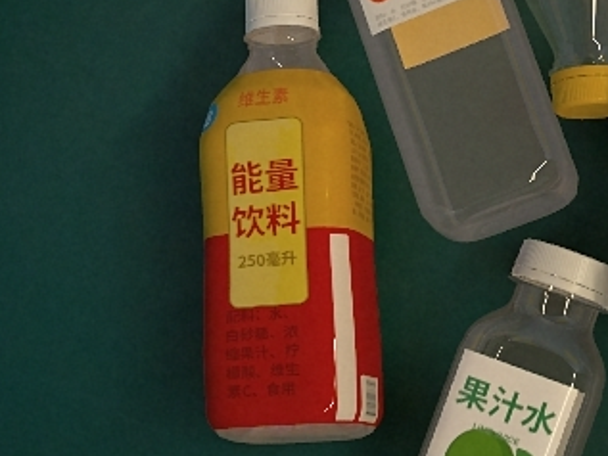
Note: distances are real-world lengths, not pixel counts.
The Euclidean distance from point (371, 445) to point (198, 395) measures 7.8 cm.
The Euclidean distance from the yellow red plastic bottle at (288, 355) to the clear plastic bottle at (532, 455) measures 9.9 cm.
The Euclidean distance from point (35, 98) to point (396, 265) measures 18.5 cm.
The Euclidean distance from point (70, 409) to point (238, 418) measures 11.8 cm.
